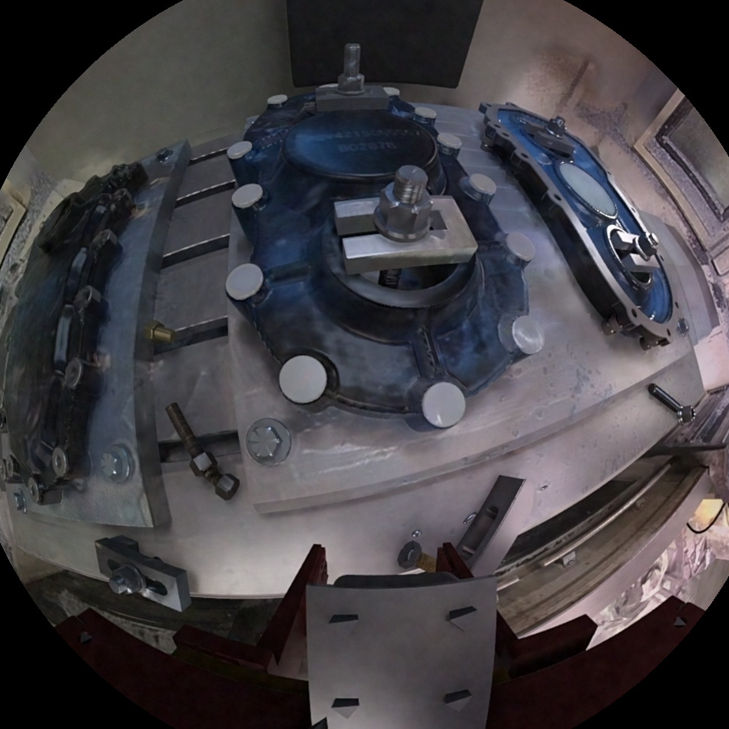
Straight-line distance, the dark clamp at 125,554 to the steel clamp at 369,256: 288 mm.
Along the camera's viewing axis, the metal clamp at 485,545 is 157 mm out.
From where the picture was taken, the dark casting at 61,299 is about 153 mm away.
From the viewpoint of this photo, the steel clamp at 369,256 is 134 mm away.
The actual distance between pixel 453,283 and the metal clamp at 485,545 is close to 174 mm.
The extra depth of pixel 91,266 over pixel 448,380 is 27 mm.
